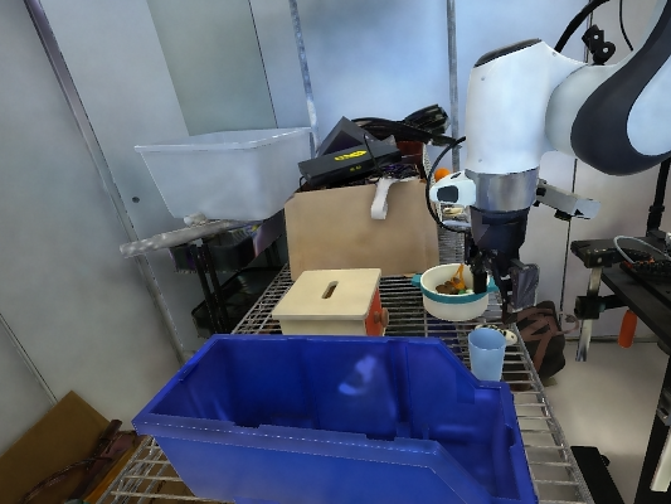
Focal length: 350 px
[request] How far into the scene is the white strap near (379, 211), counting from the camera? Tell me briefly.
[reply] 78.3 centimeters.
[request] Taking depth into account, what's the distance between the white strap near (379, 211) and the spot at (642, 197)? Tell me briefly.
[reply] Just about 115.2 centimeters.
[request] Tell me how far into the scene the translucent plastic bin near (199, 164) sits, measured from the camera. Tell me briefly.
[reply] Somewhere near 109.6 centimeters.
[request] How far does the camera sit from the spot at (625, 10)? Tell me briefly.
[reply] About 103.2 centimeters.
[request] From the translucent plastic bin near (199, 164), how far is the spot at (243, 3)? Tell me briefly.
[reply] Estimated: 66.1 centimeters.
